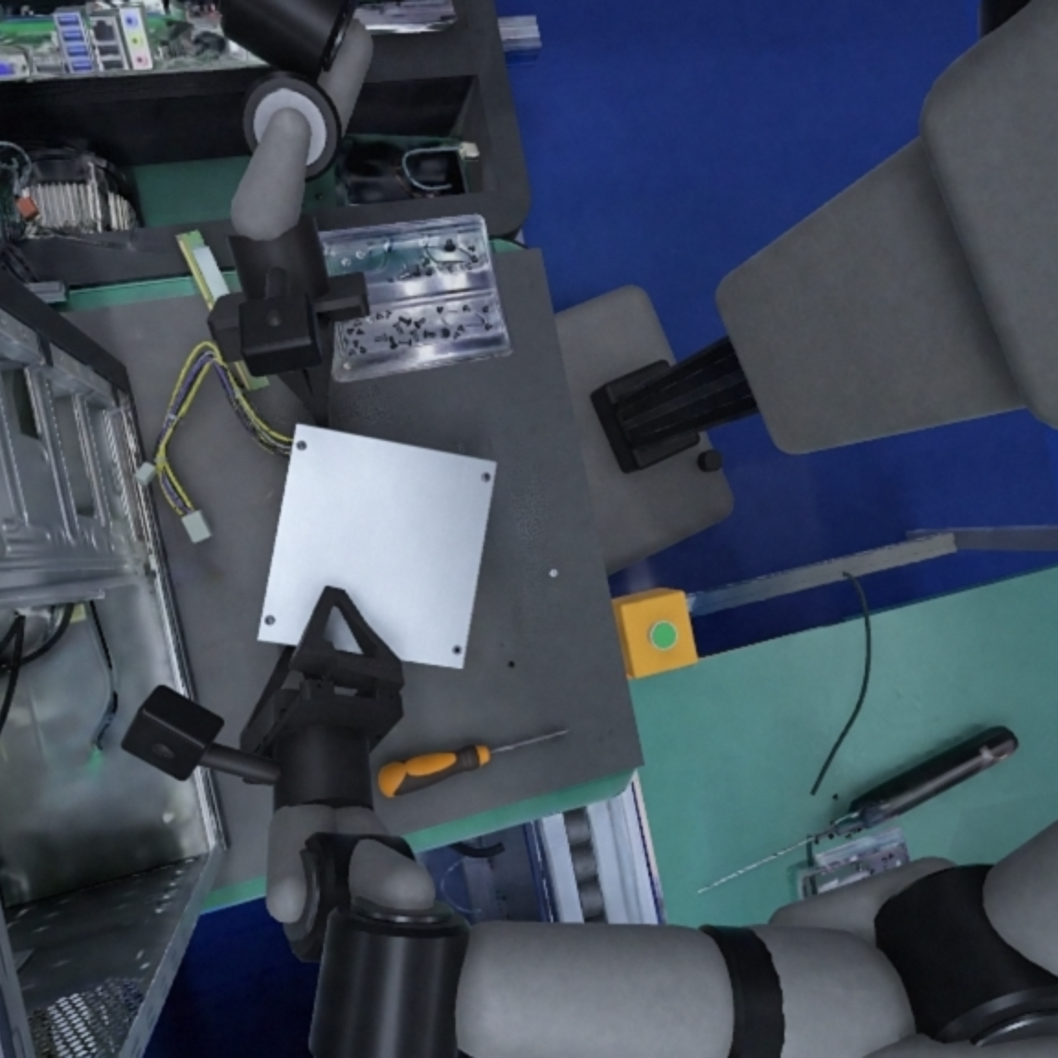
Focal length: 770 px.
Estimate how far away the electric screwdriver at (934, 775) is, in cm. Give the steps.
Actual span ~ 24.4 cm
Edges: (815, 838), (1014, 734)
Span in pixels = sqrt((1014 - 815)**2 + (838 - 734)**2) = 225 px
Depth = focal length * actual span / span in pixels = 770 * 24.4 / 225 = 83.5 cm
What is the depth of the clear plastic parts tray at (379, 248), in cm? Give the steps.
Actual span ~ 11.6 cm
Edges: (405, 222), (422, 368)
Span in pixels = sqrt((422 - 405)**2 + (368 - 222)**2) = 147 px
Depth = focal length * actual span / span in pixels = 770 * 11.6 / 147 = 60.8 cm
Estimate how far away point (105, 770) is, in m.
0.564
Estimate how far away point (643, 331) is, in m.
1.389
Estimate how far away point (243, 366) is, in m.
0.596
